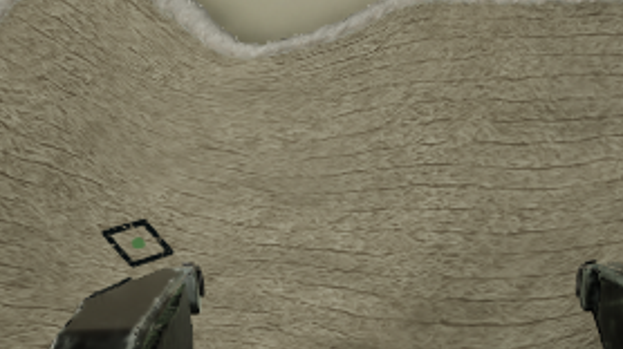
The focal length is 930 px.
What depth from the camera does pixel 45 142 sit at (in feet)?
0.79

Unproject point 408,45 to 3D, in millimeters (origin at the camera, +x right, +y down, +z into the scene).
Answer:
(28, -37, 263)

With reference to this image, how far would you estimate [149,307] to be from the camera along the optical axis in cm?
8.2

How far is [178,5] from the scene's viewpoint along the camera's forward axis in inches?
10.31

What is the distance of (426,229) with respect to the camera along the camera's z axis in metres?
0.22

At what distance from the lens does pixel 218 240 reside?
0.23 meters

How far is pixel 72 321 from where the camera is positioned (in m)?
0.08

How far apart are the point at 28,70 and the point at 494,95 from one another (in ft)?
0.41

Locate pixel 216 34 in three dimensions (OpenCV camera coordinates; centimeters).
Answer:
(-2.7, -3.9, 25.6)

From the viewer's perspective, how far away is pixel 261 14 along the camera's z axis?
0.901ft

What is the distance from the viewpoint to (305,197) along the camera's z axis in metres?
0.23

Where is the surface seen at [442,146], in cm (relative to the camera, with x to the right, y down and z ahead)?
(3.3, -0.7, 23.7)

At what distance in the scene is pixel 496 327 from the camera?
0.676 ft

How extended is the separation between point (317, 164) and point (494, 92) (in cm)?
5.1
